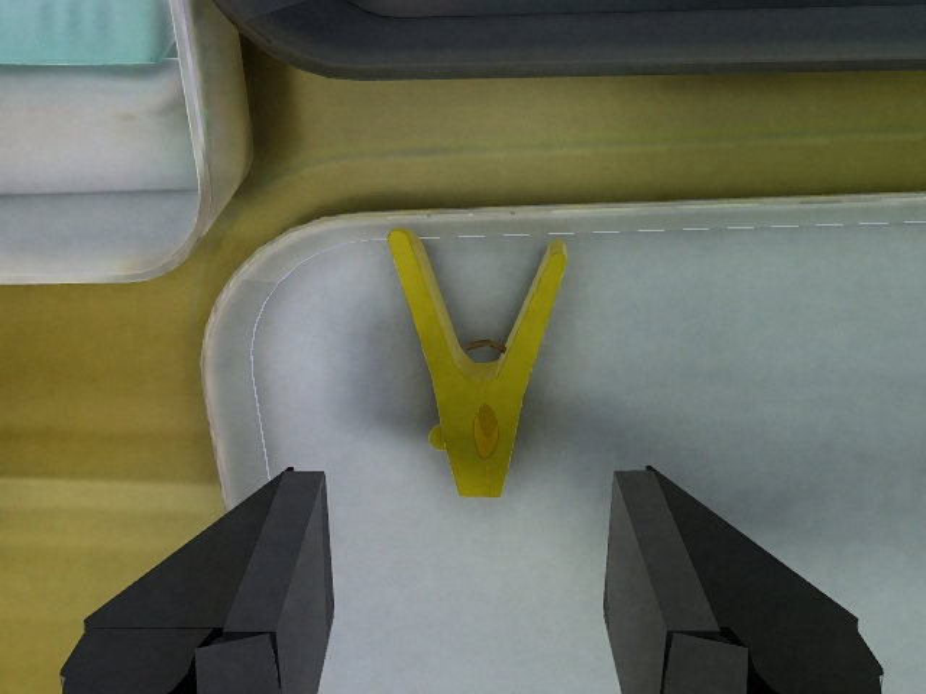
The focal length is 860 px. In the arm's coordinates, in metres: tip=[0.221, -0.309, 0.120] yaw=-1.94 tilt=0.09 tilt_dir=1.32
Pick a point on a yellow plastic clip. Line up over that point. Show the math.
Yellow plastic clip: at (482, 460)
Going straight down, the gripper lands at: (489, 405)
Offset right in the image ≈ 0.000 m
Offset up in the image ≈ -0.008 m
Image right, in the arm's axes = (cos(yaw), sin(yaw)) = (cos(-1.94), sin(-1.94)) = (-0.361, -0.933)
Image up, in the arm's axes = (-sin(yaw), cos(yaw)) = (0.933, -0.361)
Move = offset right · image right + offset up · image up = 0.000 · (-0.361, -0.933) + (-0.008) · (0.933, -0.361) = (-0.007, 0.003) m
Target = tip + move = (0.221, -0.309) + (-0.007, 0.003) = (0.214, -0.306) m
Distance to move = √((-0.007)² + 0.003²) = 0.008 m
Lined up before moving (within 0.02 m)? 0.008 < 0.02, so yes
